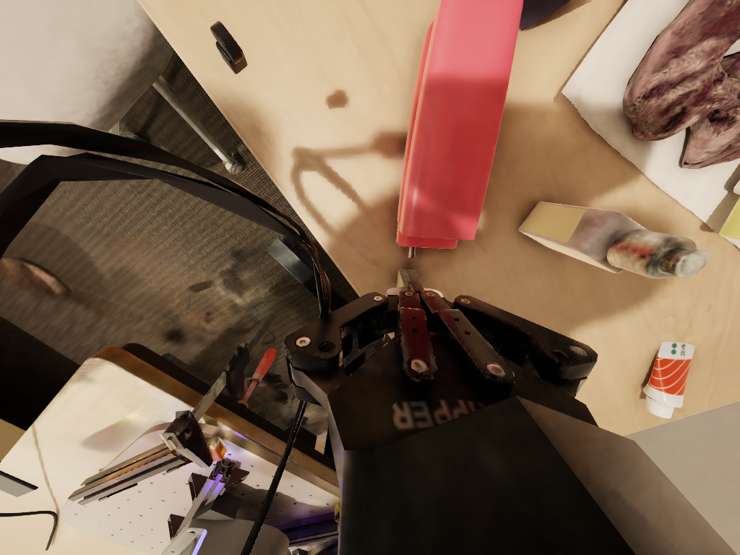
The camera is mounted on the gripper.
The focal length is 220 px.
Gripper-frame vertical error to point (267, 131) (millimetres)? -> Up 100 mm.
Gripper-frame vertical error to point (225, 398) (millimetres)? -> Down 240 mm.
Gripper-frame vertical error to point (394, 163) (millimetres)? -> Up 82 mm.
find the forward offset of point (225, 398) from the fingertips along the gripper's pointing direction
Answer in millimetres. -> 77 mm.
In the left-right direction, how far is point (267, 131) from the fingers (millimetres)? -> Left 90 mm.
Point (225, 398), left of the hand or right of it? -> Left.
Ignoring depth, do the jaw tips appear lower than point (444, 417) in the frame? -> No.
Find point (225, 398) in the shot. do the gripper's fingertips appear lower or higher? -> Higher.
